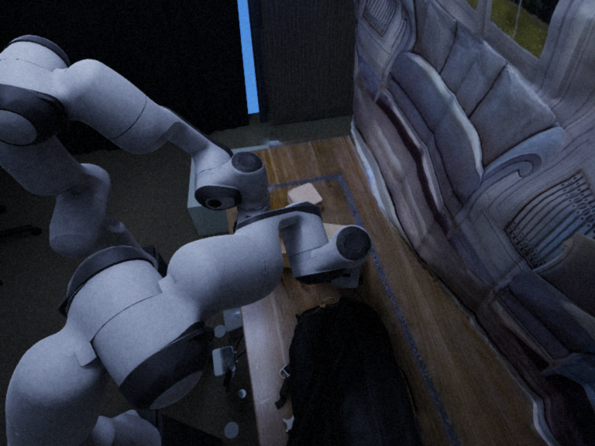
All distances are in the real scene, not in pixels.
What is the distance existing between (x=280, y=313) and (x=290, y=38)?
2056 millimetres

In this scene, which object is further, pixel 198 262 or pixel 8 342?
pixel 8 342

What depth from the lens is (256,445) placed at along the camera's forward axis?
1.601m

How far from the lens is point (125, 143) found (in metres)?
0.659

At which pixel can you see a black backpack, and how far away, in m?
[327,374], 0.881 m

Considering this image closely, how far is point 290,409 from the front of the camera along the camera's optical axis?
91.0 cm

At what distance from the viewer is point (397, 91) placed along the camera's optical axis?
1177 millimetres

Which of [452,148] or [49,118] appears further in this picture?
[452,148]

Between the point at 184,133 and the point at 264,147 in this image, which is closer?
the point at 184,133

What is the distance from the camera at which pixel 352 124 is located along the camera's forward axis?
5.089ft

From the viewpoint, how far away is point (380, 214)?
1272 mm

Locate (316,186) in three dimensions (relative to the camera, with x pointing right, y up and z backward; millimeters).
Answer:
(73, 141, -1351)

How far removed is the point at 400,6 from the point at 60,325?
219.8cm

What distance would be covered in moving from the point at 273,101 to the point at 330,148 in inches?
58.98

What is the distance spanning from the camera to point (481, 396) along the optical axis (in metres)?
0.924

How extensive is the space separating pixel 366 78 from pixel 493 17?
0.605m

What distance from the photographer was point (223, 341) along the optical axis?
1.872 m

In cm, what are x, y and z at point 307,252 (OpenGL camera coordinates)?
(2.0, -6.0, -72.4)
